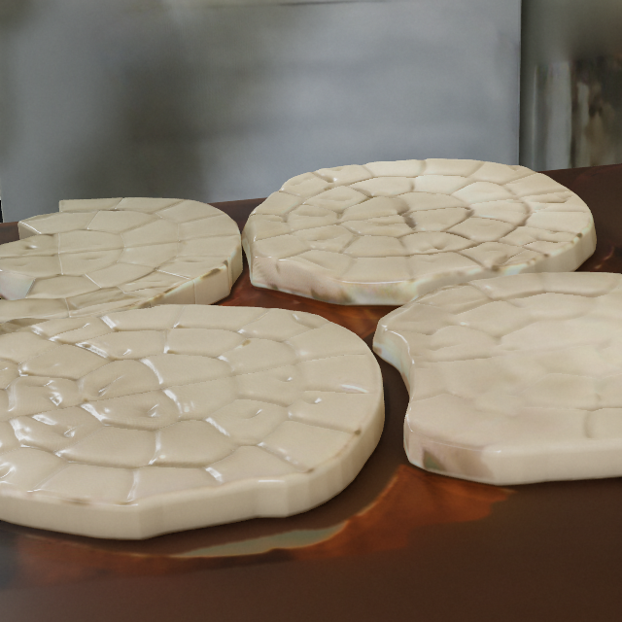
Depth reading at the surface at x=352, y=444? -> By my estimate, the surface at x=352, y=444 is 30.4 inches from the camera.
Which is nearer to the camera, would you say: the cream patterned disc near x=285, y=408 or the surface at x=85, y=196? -> From the camera's viewpoint, the closer of the cream patterned disc near x=285, y=408 and the surface at x=85, y=196 is the cream patterned disc near x=285, y=408.
Need to know the nearer one: the surface at x=116, y=312 or the surface at x=422, y=140. -> Depth-wise, of the surface at x=116, y=312 and the surface at x=422, y=140, the nearer is the surface at x=116, y=312.
Give the depth of the surface at x=2, y=8 relative to the camera. -> From the lens, the surface at x=2, y=8 is about 70.9 inches away.
In three-dimensional space, how far apart are the cream patterned disc near x=285, y=408 and the surface at x=2, y=8? -> From the cream patterned disc near x=285, y=408 to the surface at x=2, y=8 it is 44.8 inches.
The surface at x=367, y=350: more than 51 inches from the lens or not? (Y/N) -> N
how far apart the surface at x=116, y=312 and the surface at x=575, y=478 -> The distance of the surface at x=116, y=312 from the surface at x=575, y=478 is about 13.3 inches.
